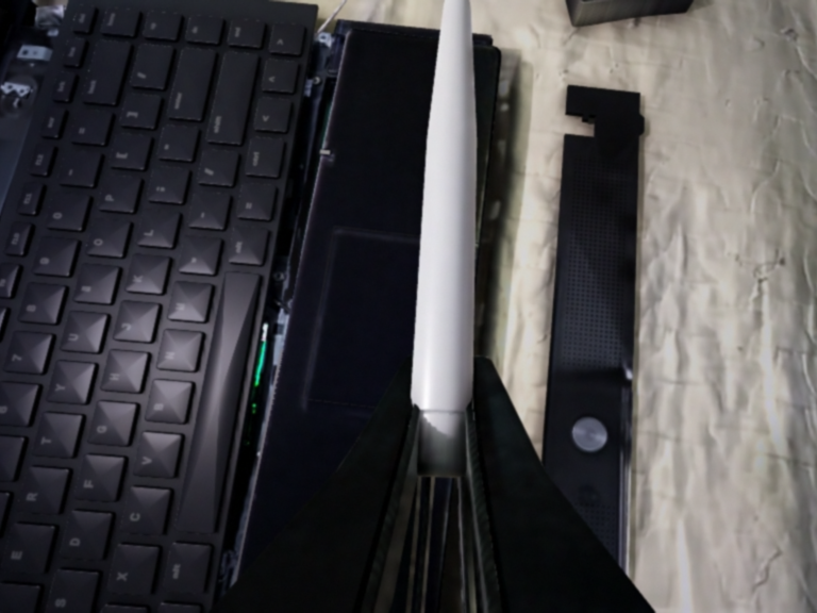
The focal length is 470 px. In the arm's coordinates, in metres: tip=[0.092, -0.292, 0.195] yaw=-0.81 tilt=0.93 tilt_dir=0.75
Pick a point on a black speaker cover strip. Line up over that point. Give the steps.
Black speaker cover strip: at (600, 466)
Where the gripper would land: (443, 396)
Offset right in the image ~ 0.066 m
Offset up in the image ~ -0.029 m
Image right, in the arm's axes = (cos(yaw), sin(yaw)) = (cos(-0.81), sin(-0.81)) = (0.689, -0.724)
Image up, in the arm's axes = (-sin(yaw), cos(yaw)) = (0.724, 0.689)
Move = offset right * image right + offset up * image up = 0.066 * (0.689, -0.724) + (-0.029) * (0.724, 0.689) = (0.024, -0.068) m
Goal = tip + move = (0.092, -0.292) + (0.024, -0.068) = (0.116, -0.360) m
Distance to move = sqrt(0.024**2 + (-0.068)**2) = 0.072 m
Lined up before the move (within 0.02 m)? 0.072 >= 0.02, so no
